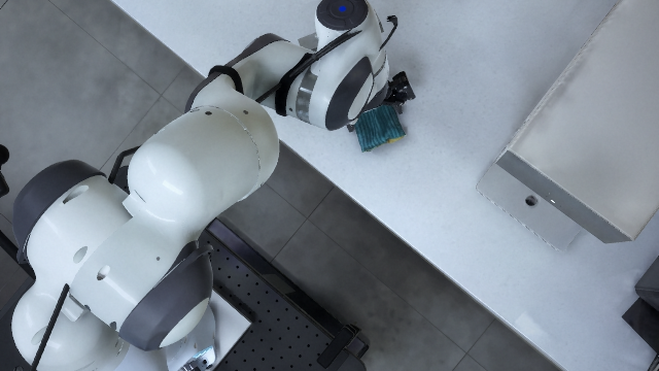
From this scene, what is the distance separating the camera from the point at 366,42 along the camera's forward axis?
37.93 inches

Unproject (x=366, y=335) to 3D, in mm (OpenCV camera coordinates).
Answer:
(105, 429, 2075)

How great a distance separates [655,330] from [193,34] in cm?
94.6

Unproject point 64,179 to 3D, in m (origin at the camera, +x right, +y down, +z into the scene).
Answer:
(-0.257, -0.005, 0.702)

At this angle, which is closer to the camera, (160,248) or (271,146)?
(160,248)

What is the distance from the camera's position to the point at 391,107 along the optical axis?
126.0 centimetres

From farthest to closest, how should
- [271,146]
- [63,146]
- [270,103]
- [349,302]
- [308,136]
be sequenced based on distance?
[63,146], [349,302], [308,136], [270,103], [271,146]

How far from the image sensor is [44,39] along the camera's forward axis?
2.273 meters

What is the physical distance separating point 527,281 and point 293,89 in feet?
1.775

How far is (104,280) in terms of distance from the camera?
0.678 metres

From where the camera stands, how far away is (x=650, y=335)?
1185 millimetres

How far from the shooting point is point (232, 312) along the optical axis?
134.8 centimetres

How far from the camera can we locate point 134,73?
7.319ft

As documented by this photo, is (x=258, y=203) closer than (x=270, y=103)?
No

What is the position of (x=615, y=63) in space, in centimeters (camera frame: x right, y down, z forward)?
(33.8, -14.4, 85.6)

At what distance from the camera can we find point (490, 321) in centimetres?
204.5

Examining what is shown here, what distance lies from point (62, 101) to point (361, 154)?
4.377 ft

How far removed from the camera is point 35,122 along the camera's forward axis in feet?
7.371

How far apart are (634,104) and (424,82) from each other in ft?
1.545

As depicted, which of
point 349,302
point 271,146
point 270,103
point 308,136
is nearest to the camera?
point 271,146

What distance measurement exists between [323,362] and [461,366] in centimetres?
82.3

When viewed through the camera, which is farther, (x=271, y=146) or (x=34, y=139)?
(x=34, y=139)

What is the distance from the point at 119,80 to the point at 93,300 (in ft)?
5.441
